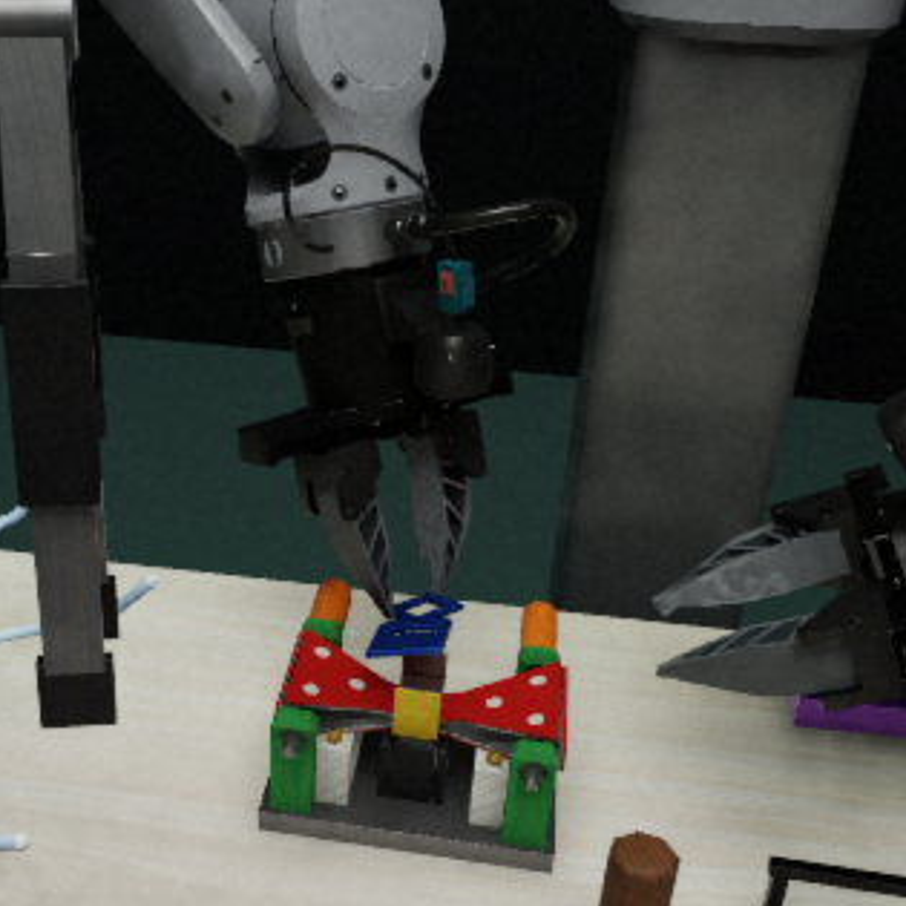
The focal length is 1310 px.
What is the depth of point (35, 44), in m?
0.259
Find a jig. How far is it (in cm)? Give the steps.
Position in the image: (453, 809)
Edges: (270, 770), (554, 809)
Size in the image = sqrt((554 - 270)**2 + (809 - 770)**2) = 287 px
Real size ~ 12.2 cm
Distance = focal length * real size / size in the image = 1310 * 12.2 / 287 = 55.7 cm
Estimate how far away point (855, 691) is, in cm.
48.6
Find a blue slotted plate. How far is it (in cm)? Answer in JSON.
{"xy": [435, 634], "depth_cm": 57.5}
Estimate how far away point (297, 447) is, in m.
0.567
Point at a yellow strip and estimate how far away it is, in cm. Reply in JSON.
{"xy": [418, 720], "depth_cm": 57.2}
